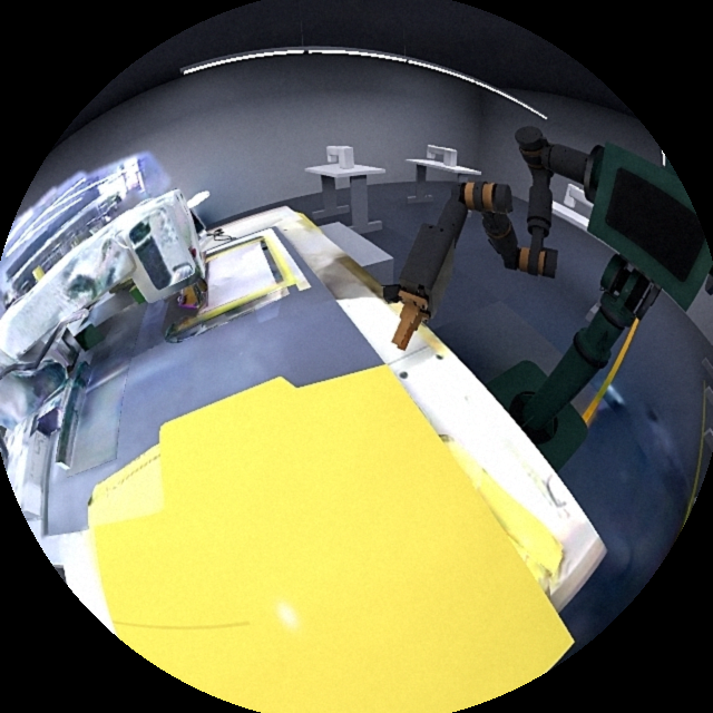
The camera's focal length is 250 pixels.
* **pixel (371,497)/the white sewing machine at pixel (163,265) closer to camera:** Pixel (371,497)
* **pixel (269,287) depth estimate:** 55.4 cm
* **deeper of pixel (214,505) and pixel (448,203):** Pixel (448,203)
